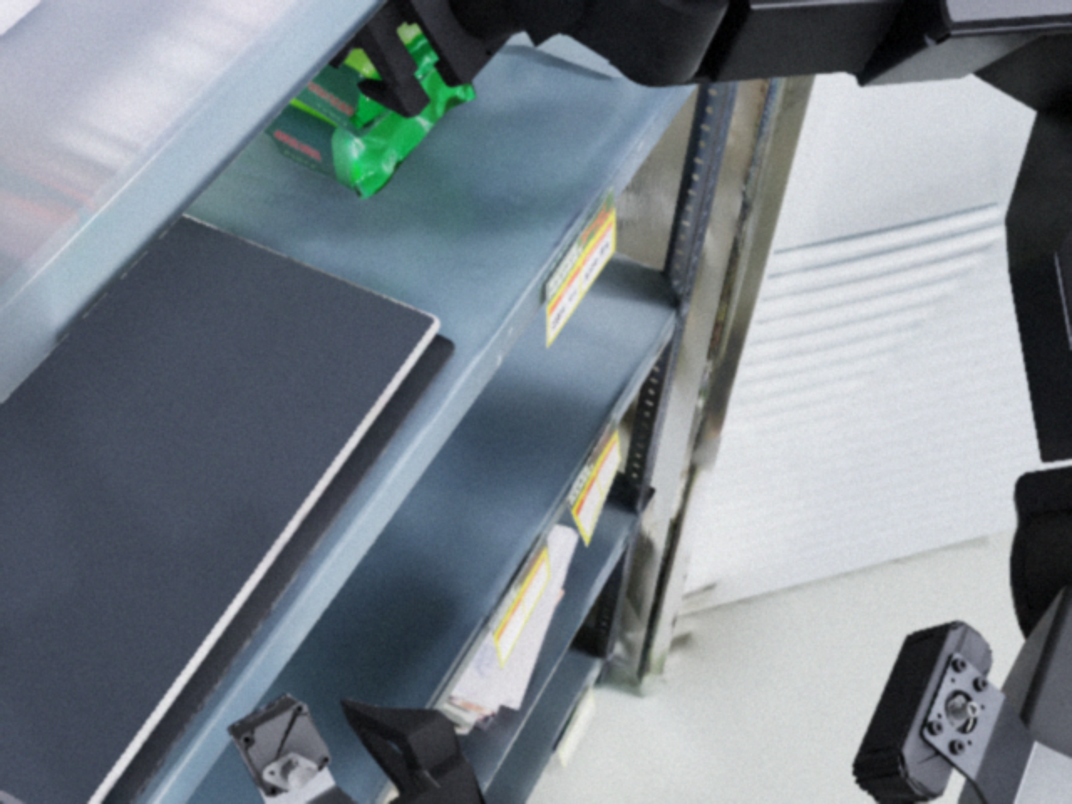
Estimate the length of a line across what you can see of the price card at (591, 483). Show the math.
Actual span: about 10.7 cm
Opposite edges: (576, 524), (616, 420)
Apparent span = sqrt((616 - 576)^2 + (524 - 420)^2) = 111 px
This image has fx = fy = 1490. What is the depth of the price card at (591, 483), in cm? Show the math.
Distance from the camera = focal length * actual span / apparent span = 1490 * 10.7 / 111 = 143.6 cm
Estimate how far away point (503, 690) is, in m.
1.527
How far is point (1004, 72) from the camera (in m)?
0.926
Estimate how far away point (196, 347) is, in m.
0.882
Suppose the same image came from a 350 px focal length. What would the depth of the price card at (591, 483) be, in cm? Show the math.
Distance from the camera = focal length * actual span / apparent span = 350 * 10.7 / 111 = 33.7 cm
